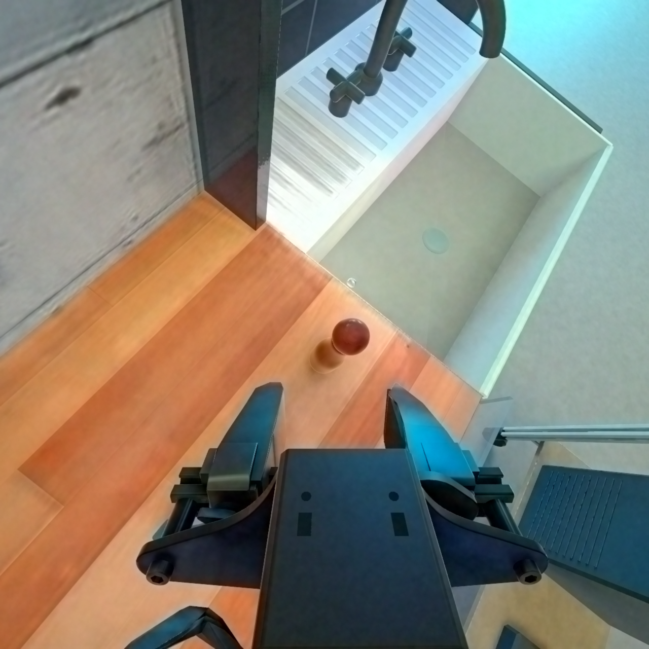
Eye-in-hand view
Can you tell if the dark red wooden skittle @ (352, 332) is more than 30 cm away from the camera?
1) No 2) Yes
1)

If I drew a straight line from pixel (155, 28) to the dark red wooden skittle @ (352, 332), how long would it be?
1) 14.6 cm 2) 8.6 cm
1)

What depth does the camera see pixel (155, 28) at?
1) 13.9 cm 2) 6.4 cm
1)

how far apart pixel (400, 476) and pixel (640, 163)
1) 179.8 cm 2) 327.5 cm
1)

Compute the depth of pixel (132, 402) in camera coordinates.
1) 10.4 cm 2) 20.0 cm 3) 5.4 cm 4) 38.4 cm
2)

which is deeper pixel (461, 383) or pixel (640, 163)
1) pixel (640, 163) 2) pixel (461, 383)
1)

